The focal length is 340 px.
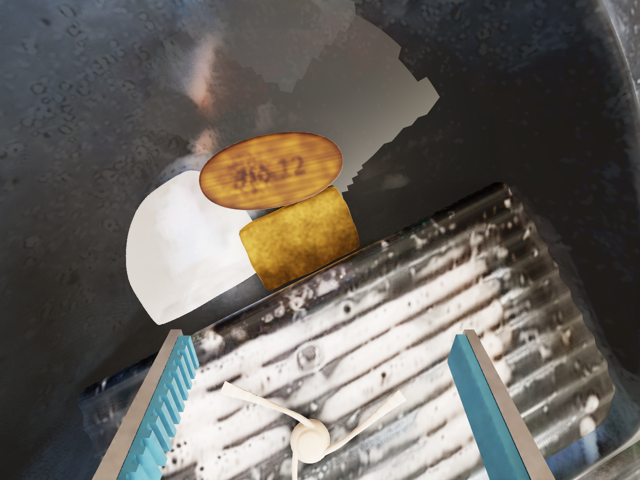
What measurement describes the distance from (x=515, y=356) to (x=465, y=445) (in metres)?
0.080

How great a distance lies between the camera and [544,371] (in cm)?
27.8

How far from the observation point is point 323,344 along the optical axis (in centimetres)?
27.6

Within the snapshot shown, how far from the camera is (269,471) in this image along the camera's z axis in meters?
0.259

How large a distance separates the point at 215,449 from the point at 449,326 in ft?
0.673

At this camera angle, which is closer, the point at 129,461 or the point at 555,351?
the point at 129,461

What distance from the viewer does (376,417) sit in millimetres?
255

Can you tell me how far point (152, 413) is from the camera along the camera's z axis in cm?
9.6

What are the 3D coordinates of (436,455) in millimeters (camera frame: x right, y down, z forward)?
(90, 166, 265)

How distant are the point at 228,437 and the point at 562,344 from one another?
0.911 feet

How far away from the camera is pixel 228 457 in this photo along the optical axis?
25.9 centimetres

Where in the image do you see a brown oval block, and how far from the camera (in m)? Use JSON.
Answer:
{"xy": [248, 171], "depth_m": 0.309}

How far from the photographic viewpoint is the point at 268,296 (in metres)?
0.283

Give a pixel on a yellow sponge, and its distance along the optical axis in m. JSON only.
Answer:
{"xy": [300, 253], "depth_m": 0.344}

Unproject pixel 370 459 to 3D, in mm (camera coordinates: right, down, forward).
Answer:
(39, 168, 262)

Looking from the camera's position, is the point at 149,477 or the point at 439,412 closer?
the point at 149,477

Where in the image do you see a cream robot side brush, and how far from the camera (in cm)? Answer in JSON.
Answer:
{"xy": [305, 440], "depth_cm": 25.0}

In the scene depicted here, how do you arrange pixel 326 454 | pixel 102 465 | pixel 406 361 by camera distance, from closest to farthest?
pixel 102 465
pixel 326 454
pixel 406 361

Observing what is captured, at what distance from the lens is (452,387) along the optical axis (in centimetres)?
27.3

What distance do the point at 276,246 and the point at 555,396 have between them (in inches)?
10.53
